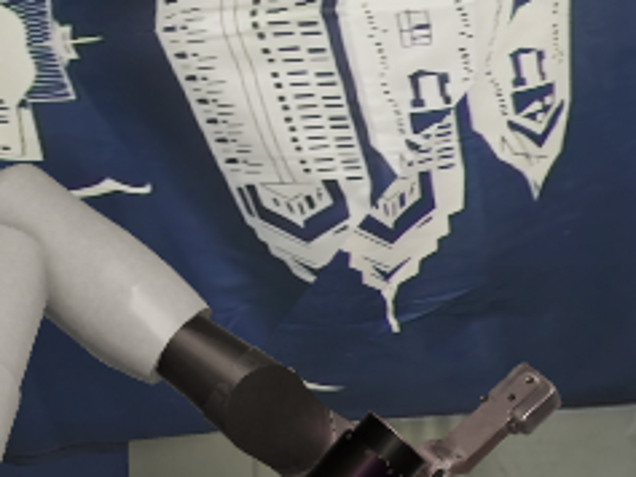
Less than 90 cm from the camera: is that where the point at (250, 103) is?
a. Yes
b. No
b
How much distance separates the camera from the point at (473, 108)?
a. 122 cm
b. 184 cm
b
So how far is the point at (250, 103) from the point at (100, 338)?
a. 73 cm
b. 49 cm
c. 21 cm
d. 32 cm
c
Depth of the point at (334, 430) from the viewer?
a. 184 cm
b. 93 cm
a
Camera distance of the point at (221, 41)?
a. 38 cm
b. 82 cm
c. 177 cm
c
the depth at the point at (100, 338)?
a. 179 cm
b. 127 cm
a
